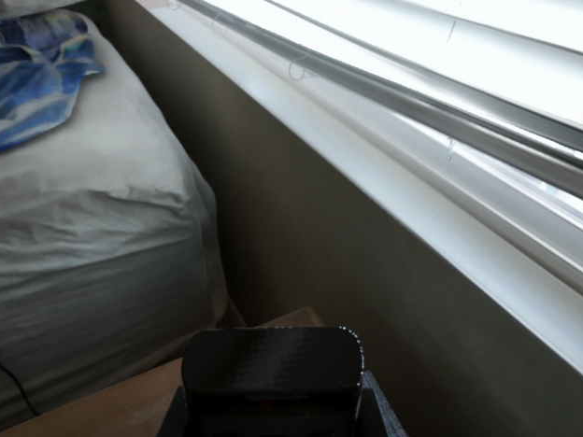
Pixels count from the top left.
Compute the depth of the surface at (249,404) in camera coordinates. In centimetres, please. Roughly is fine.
12 cm
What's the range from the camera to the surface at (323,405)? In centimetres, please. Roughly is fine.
12 cm
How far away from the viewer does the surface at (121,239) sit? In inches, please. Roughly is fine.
25 in
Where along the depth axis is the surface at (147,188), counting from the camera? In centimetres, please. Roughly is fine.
69 cm
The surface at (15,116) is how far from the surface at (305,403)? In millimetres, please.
895 mm
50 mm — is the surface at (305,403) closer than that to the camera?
no
